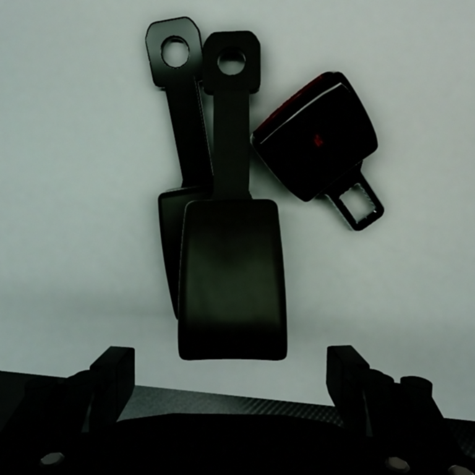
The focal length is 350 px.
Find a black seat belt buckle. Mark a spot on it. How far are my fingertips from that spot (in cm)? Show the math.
Where the fingertips would meet: at (230, 365), depth ≈ 13.0 cm
Black seat belt buckle: at (245, 318), depth ≈ 15.7 cm
Forward = object depth - fingertip depth = 15.7 - 13.0 = 2.7 cm
Right of the fingertips ≈ 0.6 cm
Down from the fingertips ≈ -1.1 cm
Total distance = √(forward² + right² + down²) = √(2.7² + 0.6² + (-1.1)²) = 3.0 cm
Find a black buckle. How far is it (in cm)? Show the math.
Pixel: (314, 163)
Edges: (290, 191), (374, 128)
Apparent size = √((374 - 290)² + (191 - 128)²) = 105 px
Physical size ≈ 4.9 cm
Distance = focal length × physical size / apparent size = 350 × 4.9 / 105 = 16.3 cm
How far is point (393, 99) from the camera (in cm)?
19.1
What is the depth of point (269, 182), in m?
0.207
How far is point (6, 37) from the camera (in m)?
0.185
